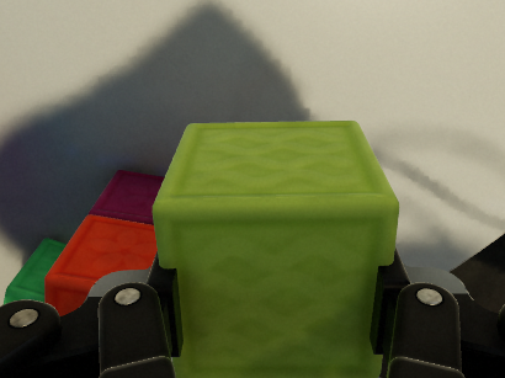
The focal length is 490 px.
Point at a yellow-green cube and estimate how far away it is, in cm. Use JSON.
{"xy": [278, 207], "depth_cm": 10.5}
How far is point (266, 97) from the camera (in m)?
0.281
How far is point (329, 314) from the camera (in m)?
0.117
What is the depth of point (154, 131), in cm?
29.2
